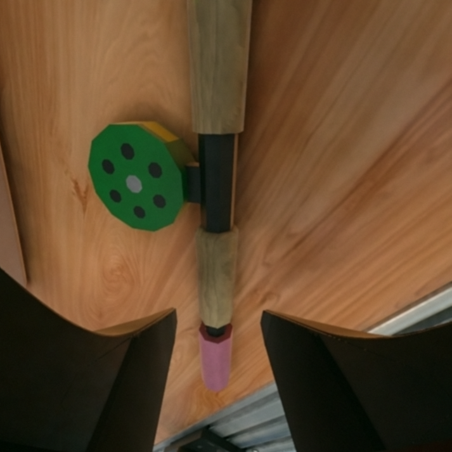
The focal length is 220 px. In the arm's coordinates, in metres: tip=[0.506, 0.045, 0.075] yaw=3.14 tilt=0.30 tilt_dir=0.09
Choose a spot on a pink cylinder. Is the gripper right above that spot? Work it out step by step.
Pink cylinder: pixel (216, 363)
Going straight down, the gripper lands at: (223, 292)
Gap right in the picture: about -0.002 m
Gap up in the picture: about -0.071 m
Picture right, in the arm's axes = (cos(yaw), sin(yaw)) = (cos(3.14), sin(3.14)) = (-1.000, 0.002)
Picture up, in the arm's axes = (-sin(yaw), cos(yaw)) = (-0.002, -1.000)
Move = gap right * picture right + gap up * picture up = -0.002 * (-1.000, 0.002) + (-0.071) * (-0.002, -1.000) = (0.002, 0.071) m
Goal = tip + move = (0.506, 0.045) + (0.002, 0.071) = (0.508, 0.116) m
Distance to move = sqrt(0.002^2 + 0.071^2) = 0.071 m
Lined up (within 0.02 m)? 0.071 >= 0.02, so no
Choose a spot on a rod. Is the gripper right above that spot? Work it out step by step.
Rod: pixel (133, 184)
Going straight down, the gripper lands at: (223, 292)
Gap right in the picture: about -0.047 m
Gap up in the picture: about 0.061 m
Picture right, in the arm's axes = (cos(yaw), sin(yaw)) = (cos(3.14), sin(3.14)) = (-1.000, 0.002)
Picture up, in the arm's axes = (-sin(yaw), cos(yaw)) = (-0.002, -1.000)
Move = gap right * picture right + gap up * picture up = -0.047 * (-1.000, 0.002) + 0.061 * (-0.002, -1.000) = (0.047, -0.061) m
Goal = tip + move = (0.506, 0.045) + (0.047, -0.061) = (0.553, -0.016) m
Distance to move = sqrt(0.047^2 + (-0.061)^2) = 0.077 m
Lined up (within 0.02 m)? 0.077 >= 0.02, so no
